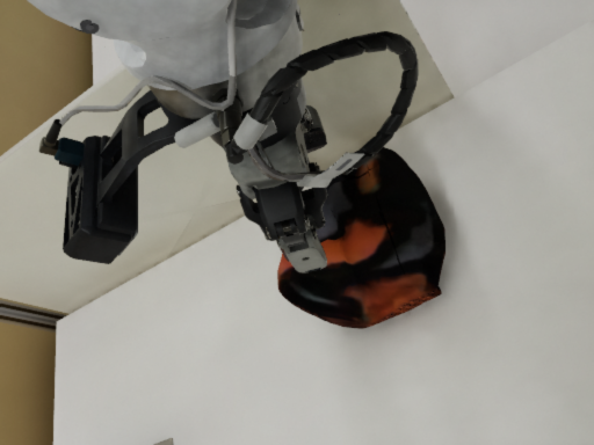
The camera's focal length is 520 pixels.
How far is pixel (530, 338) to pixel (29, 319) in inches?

roughly 24.0 inches

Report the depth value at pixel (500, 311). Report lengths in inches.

roughly 15.3 inches

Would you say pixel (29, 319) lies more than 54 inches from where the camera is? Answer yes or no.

no

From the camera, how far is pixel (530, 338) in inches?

roughly 14.6 inches

